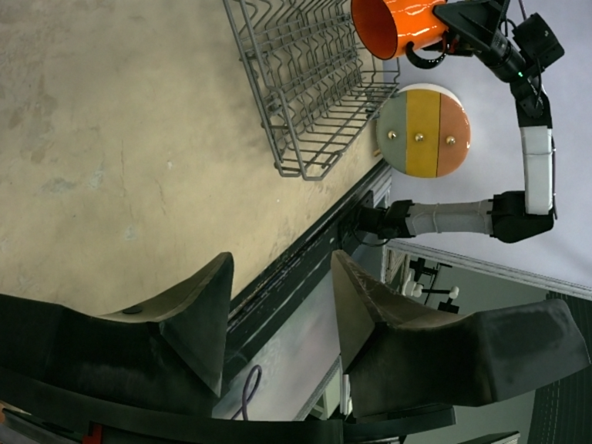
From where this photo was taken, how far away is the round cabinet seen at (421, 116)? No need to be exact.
roughly 67 centimetres
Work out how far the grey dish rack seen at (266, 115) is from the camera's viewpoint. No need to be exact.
roughly 35 centimetres
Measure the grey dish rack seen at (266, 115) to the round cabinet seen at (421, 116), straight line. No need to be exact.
roughly 48 centimetres
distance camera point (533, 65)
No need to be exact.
roughly 32 centimetres
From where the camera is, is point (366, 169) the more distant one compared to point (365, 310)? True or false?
true
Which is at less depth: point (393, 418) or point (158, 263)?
point (393, 418)
